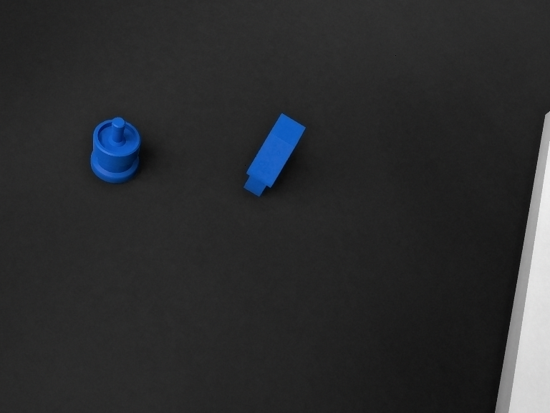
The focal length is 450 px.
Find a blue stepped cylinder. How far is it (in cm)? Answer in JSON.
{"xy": [110, 156], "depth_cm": 12.9}
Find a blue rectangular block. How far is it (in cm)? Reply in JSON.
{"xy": [272, 161], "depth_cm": 14.3}
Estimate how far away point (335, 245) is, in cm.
15.9
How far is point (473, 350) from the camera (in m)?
0.158
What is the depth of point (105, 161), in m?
0.132
